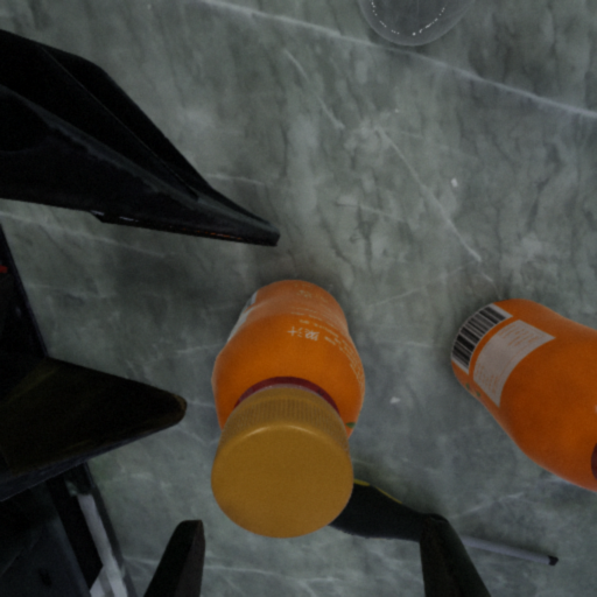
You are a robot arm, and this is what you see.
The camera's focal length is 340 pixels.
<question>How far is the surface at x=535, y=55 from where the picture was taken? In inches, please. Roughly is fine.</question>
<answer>7 in</answer>
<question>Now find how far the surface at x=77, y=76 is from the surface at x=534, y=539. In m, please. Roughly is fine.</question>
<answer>0.37 m</answer>
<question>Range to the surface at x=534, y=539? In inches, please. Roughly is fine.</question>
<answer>10 in</answer>
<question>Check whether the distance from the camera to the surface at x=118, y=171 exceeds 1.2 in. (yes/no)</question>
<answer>yes</answer>
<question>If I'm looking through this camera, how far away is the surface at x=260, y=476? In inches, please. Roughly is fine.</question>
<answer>4 in</answer>
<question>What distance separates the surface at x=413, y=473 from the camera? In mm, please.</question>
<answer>235 mm</answer>
